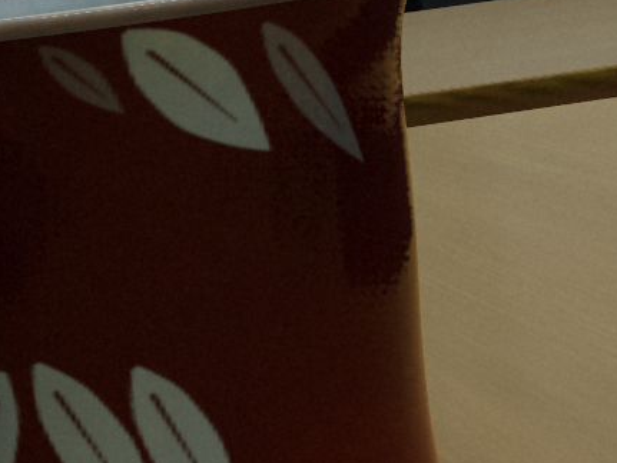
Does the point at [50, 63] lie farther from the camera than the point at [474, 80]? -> no
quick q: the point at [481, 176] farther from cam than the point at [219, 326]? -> yes
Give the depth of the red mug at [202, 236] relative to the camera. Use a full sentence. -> Relative to the camera, the red mug at [202, 236] sits at a depth of 23.9cm.
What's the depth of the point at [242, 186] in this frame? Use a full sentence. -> The distance between the lens and the point at [242, 186] is 24.0cm.
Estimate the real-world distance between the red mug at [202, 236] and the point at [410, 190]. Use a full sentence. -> Between the red mug at [202, 236] and the point at [410, 190], the distance is 4.2cm.
